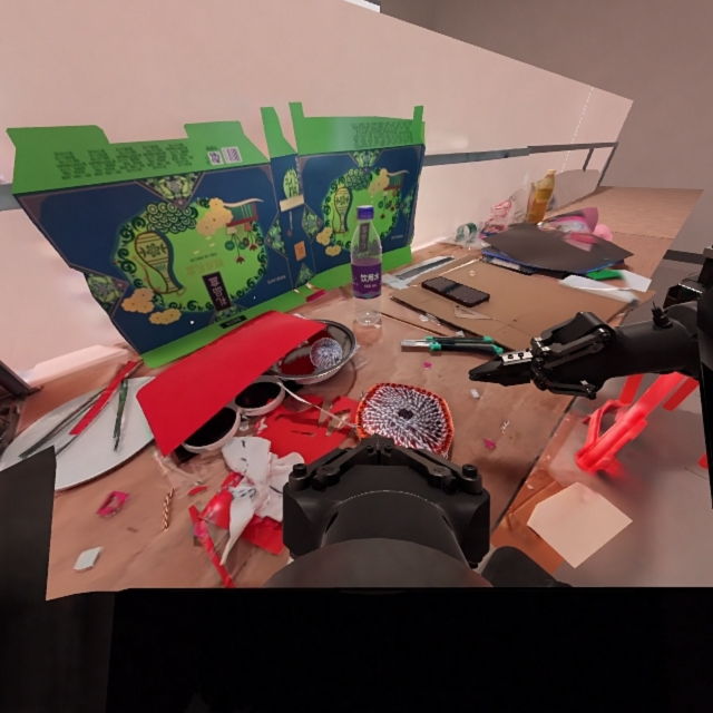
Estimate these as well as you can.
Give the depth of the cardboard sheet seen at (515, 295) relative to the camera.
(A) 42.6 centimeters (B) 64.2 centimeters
B
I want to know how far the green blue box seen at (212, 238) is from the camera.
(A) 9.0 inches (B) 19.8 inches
B
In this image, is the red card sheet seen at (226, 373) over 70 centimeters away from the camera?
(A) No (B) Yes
A
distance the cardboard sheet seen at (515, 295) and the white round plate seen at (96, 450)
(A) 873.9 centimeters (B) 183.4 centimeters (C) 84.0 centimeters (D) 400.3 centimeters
C
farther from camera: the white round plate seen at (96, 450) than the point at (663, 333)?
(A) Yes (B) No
A
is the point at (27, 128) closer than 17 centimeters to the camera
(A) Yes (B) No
B
